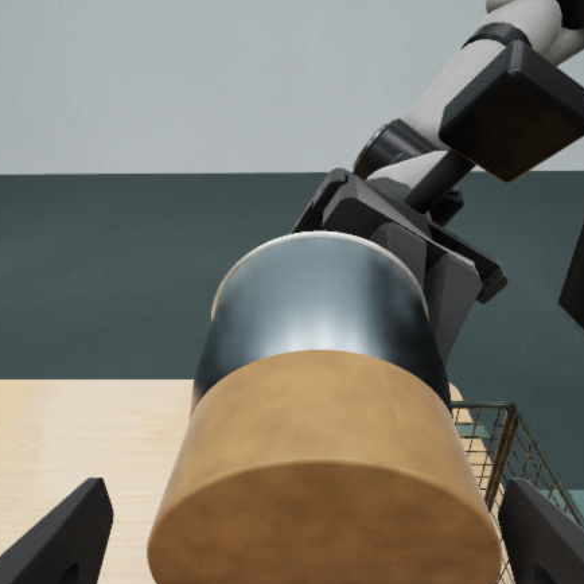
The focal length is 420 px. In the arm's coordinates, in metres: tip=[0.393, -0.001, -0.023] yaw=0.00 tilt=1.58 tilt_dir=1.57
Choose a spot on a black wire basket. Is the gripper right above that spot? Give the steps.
Black wire basket: pixel (498, 467)
Spot straight below the gripper: (306, 582)
Error right in the picture ~ 0.126 m
Error up in the picture ~ 0.128 m
Picture right, in the arm's axes = (cos(yaw), sin(yaw)) = (cos(0.00), sin(0.00)) = (1.000, 0.000)
Picture up, in the arm's axes = (-sin(yaw), cos(yaw)) = (0.000, 1.000)
Move = error right * picture right + error up * picture up = 0.126 * (1.000, 0.000) + 0.128 * (0.000, 1.000) = (0.126, 0.128) m
New position = tip + move = (0.393, -0.001) + (0.126, 0.128) = (0.519, 0.127) m
Length of the move = sqrt(0.126**2 + 0.128**2) = 0.180 m
Lined up (within 0.02 m)? 0.180 >= 0.02, so no
